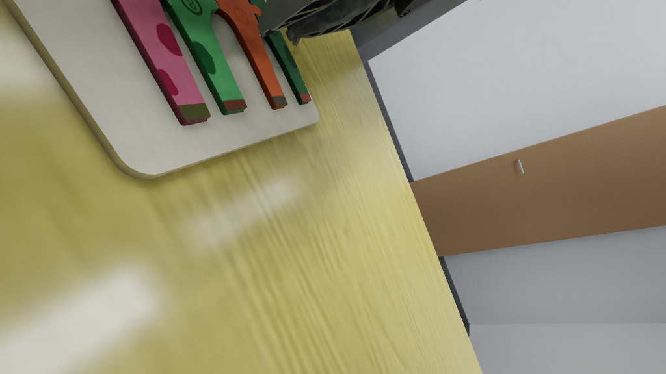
Operator: Estimate the true distance between point (181, 37) and point (261, 286). Use centimetres. Leave out the unit.
Robot: 11.5
Operator: More than 4 cm between the camera and point (125, 223)? Return a boolean.
Robot: True
Operator: Estimate the distance between the camera and point (88, 276). Use centimetres. Leave out the unit.
Robot: 7.2
